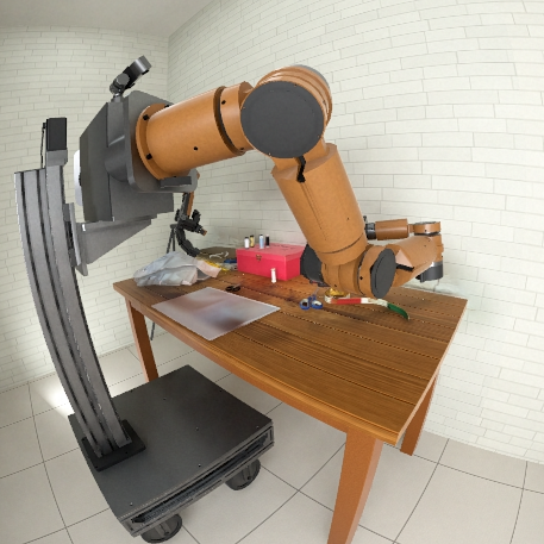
If I drew a straight line from the coiled measuring tape at [389, 306] to the whitish rectangular sheet at [226, 308], how long would it be?
Options: 83.7 in | 167.7 in | 20.8 in | 41.8 in
20.8 in
Range to the whitish rectangular sheet at [226, 308]?
Options: 65.6 in | 22.0 in | 12.8 in | 38.0 in
38.0 in
Estimate the distance from the camera to the crumpled white cloth at [174, 273].
Options: 48.9 in | 32.0 in
48.9 in
How far back from the lens is the coiled measuring tape at [389, 306]?
Options: 51.1 in | 74.7 in | 23.9 in | 35.0 in
35.0 in
